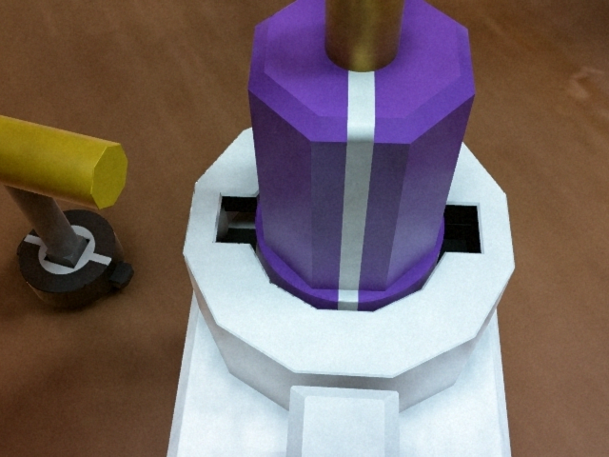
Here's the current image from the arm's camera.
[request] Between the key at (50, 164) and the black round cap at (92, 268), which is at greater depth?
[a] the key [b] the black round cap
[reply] b
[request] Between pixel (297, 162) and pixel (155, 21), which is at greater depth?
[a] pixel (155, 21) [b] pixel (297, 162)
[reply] a
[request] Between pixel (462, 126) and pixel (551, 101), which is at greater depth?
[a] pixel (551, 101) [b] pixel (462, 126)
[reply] a
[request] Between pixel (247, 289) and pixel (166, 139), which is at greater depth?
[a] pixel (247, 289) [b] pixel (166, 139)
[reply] b
